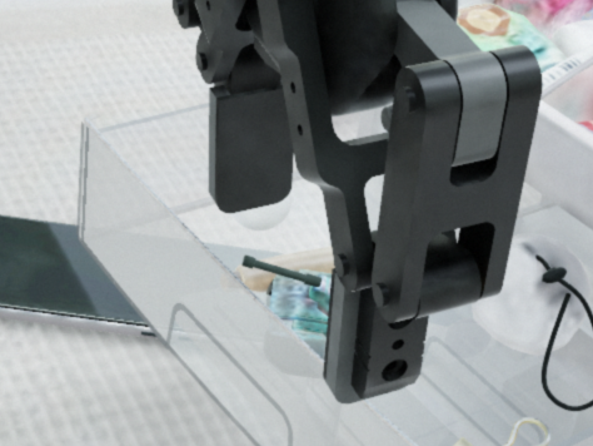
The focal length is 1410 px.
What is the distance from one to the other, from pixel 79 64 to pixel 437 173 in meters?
0.661

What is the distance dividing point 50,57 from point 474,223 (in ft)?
2.168

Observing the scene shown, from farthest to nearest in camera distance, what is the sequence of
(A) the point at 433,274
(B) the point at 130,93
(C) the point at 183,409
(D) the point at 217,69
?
(B) the point at 130,93 → (C) the point at 183,409 → (D) the point at 217,69 → (A) the point at 433,274

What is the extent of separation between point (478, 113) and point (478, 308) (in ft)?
0.776

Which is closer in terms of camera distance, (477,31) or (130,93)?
(477,31)

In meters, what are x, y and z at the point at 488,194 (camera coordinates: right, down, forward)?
(0.037, -0.005, 0.269)

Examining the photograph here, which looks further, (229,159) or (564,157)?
(564,157)

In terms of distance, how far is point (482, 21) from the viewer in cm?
53.8

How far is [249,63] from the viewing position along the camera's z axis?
0.361m

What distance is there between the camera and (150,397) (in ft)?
2.127

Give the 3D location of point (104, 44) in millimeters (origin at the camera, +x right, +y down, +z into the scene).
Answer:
(-125, -116, 919)

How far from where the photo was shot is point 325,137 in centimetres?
29.0

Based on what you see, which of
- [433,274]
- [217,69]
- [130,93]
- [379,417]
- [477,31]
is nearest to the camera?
[433,274]

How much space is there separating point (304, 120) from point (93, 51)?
2.094ft

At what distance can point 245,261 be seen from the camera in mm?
457

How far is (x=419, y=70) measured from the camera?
251 mm

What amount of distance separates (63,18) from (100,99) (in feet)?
0.354

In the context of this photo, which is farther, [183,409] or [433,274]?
[183,409]

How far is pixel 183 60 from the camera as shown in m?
0.914

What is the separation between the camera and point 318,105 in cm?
28.9

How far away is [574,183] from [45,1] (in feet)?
1.862

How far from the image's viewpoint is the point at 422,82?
24.9cm

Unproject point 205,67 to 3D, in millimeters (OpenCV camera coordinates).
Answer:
(-23, -40, 360)
